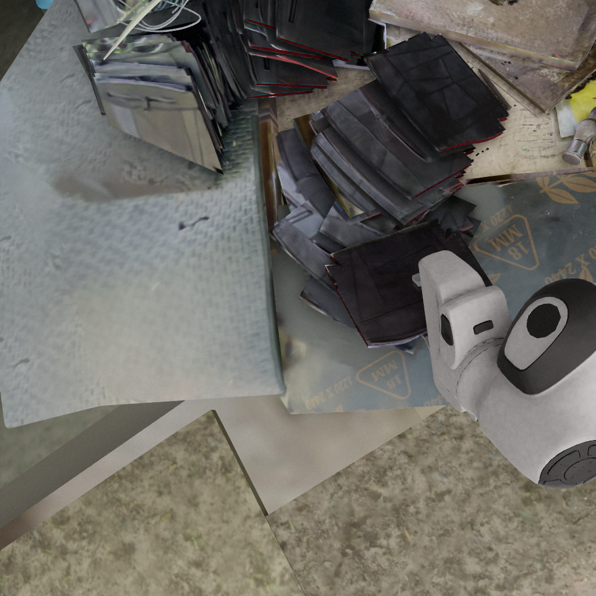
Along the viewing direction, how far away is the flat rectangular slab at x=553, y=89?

83.9 centimeters

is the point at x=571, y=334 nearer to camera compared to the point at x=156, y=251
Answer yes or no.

yes

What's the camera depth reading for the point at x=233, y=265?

82.7 centimeters

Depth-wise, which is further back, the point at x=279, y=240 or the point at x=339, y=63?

the point at x=339, y=63

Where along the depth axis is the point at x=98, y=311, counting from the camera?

87.2 centimeters

